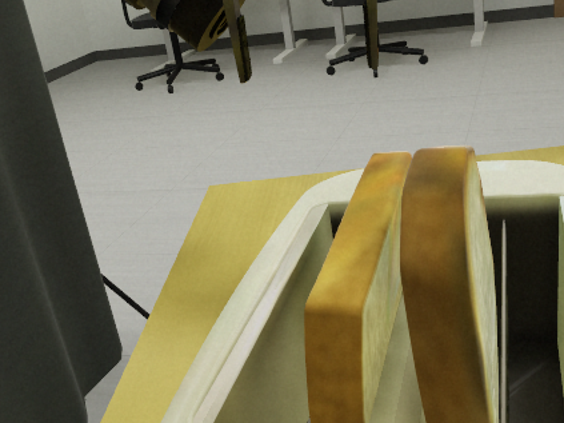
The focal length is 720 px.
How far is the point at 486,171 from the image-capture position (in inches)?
12.53

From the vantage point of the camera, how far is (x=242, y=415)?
0.21 m

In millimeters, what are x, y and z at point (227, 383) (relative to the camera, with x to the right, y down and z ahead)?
(-15, 48, 201)

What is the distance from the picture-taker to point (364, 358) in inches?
7.03

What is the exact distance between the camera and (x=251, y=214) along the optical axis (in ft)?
2.48

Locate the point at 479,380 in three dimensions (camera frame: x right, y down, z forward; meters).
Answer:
(0.044, 0.038, 0.158)

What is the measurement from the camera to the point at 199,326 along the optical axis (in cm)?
56.0

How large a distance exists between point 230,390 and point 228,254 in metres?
0.48

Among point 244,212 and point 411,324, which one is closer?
point 411,324

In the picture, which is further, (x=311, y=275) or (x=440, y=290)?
(x=311, y=275)

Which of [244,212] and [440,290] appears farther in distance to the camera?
[244,212]

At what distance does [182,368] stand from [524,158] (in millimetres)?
465

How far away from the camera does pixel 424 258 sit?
16.0cm

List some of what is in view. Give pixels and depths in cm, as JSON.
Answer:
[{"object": "bread slice", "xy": [460, 272], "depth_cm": 15.6}]

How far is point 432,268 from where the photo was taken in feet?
0.52

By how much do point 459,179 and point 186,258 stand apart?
0.52 m

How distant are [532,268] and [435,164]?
133mm

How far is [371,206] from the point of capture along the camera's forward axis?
0.22 metres
